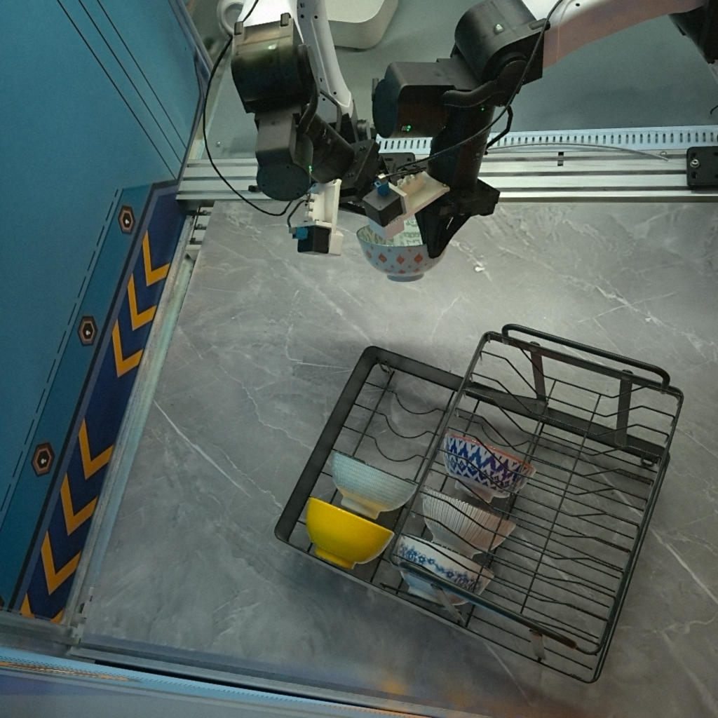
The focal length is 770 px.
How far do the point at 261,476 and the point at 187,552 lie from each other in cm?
14.0

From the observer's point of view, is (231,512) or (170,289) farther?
(170,289)

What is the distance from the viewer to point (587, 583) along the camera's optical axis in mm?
919

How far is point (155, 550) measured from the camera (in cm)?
105.7

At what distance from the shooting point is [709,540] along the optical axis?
91.0 cm

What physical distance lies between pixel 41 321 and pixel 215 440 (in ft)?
0.94

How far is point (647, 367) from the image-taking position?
28.83 inches

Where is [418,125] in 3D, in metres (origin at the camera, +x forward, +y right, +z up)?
(0.777, 0.059, 0.235)

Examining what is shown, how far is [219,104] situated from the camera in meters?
1.43

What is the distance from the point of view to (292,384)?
112.7cm

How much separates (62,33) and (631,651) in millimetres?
1054

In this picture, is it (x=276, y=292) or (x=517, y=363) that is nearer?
(x=517, y=363)

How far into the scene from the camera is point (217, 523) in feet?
3.46

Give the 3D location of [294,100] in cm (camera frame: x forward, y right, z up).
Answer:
(84.3, -7.0, 28.2)

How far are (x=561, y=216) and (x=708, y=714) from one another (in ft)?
2.24

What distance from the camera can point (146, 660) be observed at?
39.82 inches

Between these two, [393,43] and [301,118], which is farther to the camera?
[393,43]
